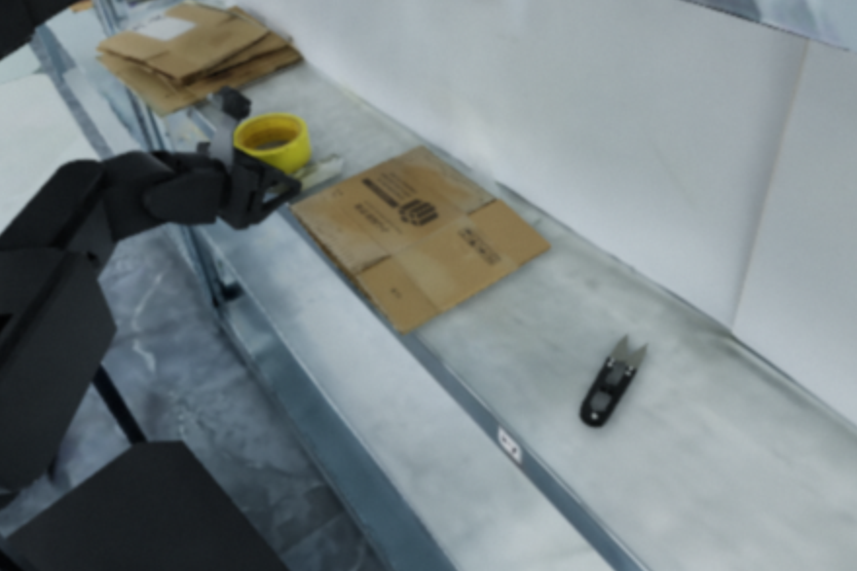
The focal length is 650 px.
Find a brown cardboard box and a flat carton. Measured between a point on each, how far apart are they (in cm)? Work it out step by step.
Brown cardboard box: at (437, 250), depth ≈ 65.9 cm
Flat carton: at (207, 28), depth ≈ 106.5 cm
Gap across the image ≈ 48.6 cm
Depth gap = 106.5 - 65.9 = 40.6 cm
Total distance = √(gap across the image² + depth gap²) = √(48.6² + 40.6²) = 63.3 cm
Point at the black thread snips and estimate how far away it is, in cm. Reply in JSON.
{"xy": [620, 355], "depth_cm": 55.0}
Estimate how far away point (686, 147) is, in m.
0.486
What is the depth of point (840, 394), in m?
0.483
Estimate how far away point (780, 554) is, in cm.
42.9
